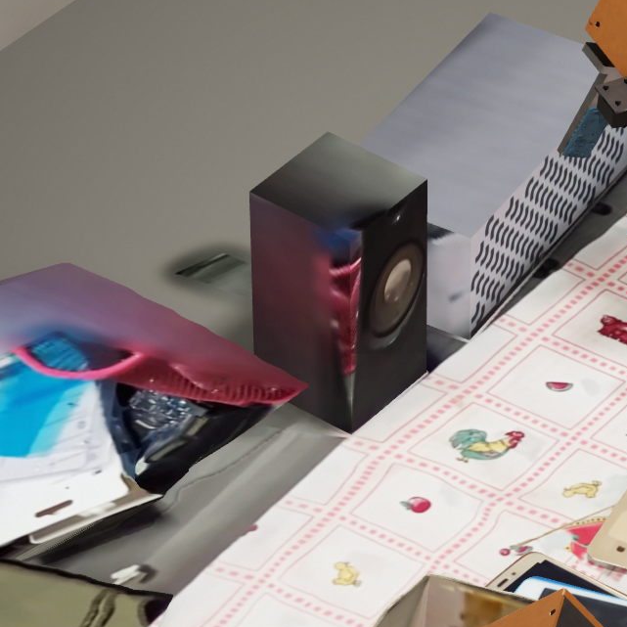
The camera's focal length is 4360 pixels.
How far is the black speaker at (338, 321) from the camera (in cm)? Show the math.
Physical span ~ 19.9 cm
Edge pixels: (338, 136), (338, 428)
Apparent span = 428 - 136 = 292 px
Distance = focal length * physical span / apparent span = 4360 * 19.9 / 292 = 297.1 cm
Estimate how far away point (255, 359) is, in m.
2.964
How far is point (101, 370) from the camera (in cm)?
293.6
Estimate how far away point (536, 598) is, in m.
2.771
